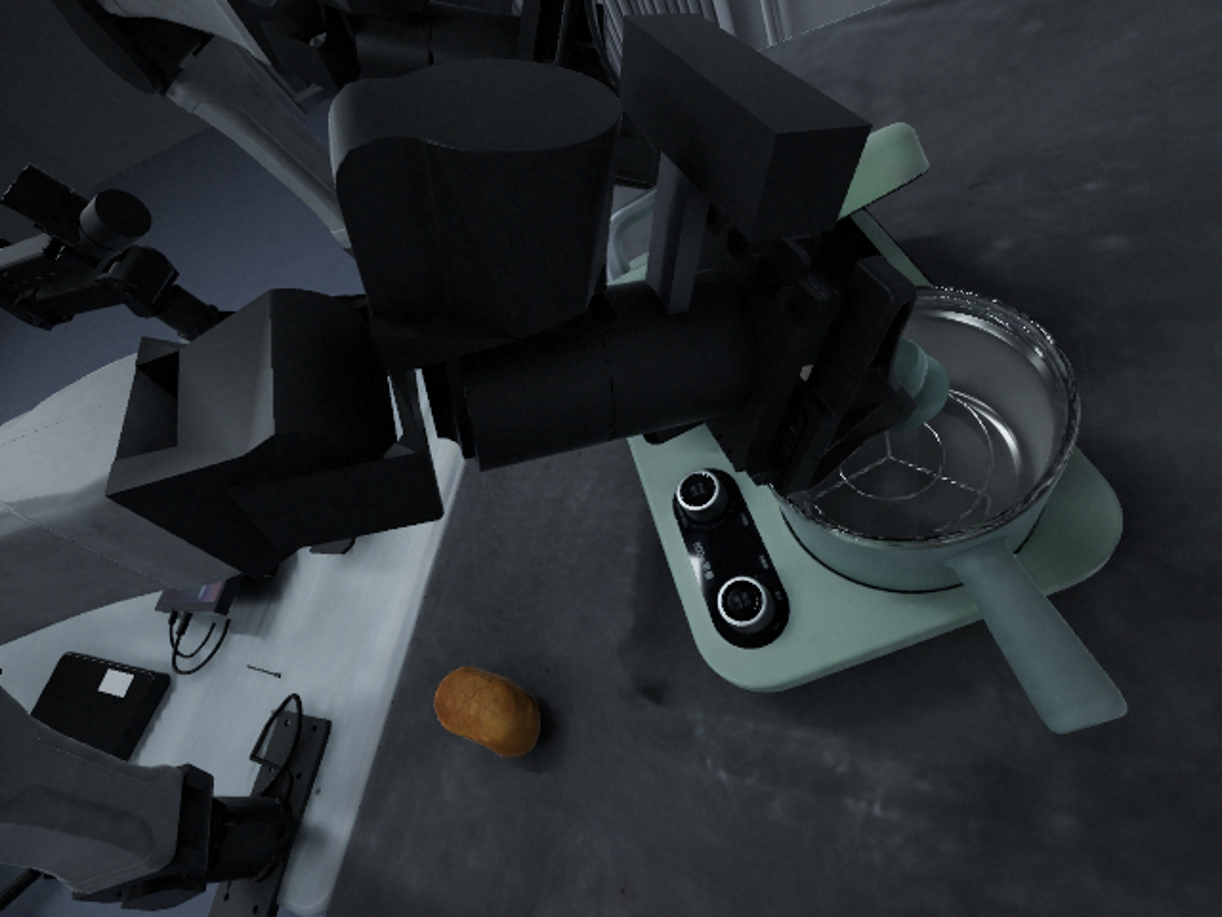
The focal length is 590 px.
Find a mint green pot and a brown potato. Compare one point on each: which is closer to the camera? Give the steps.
Mint green pot: at (1024, 625), depth ≈ 26.3 cm
Brown potato: at (463, 696), depth ≈ 45.1 cm
Compare the depths: 26.3 < 45.1
Answer: mint green pot
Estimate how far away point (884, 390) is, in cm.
24.9
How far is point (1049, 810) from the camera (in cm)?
32.2
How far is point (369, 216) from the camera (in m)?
0.13
